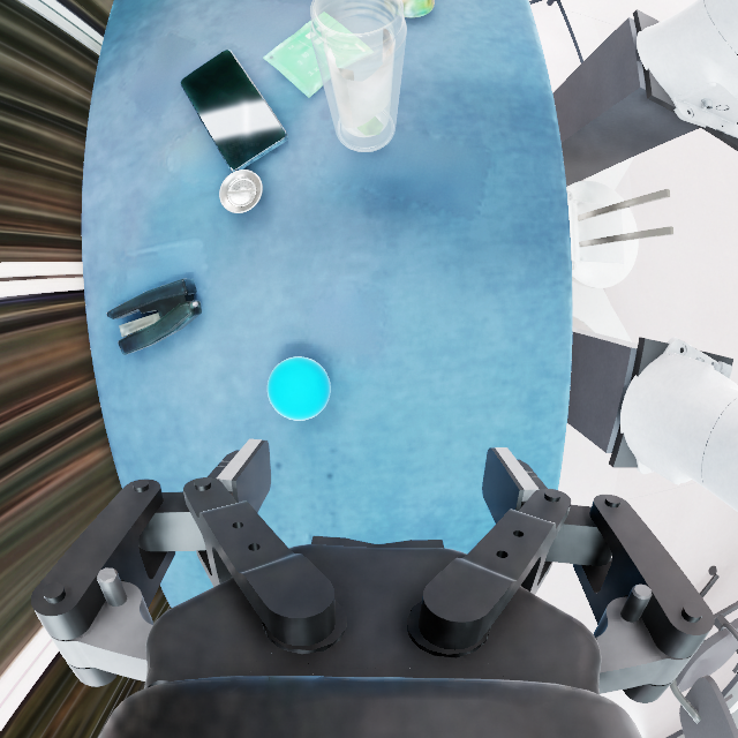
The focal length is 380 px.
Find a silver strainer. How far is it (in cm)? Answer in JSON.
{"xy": [245, 182], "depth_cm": 34.1}
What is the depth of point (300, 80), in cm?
33.3
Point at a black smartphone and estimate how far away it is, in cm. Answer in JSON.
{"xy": [228, 103], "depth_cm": 33.2}
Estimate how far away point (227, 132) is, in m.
0.340
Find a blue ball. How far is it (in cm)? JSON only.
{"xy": [287, 392], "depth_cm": 34.4}
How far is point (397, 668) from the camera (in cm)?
4.7
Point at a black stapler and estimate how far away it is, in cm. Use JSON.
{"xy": [183, 307], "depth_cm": 36.6}
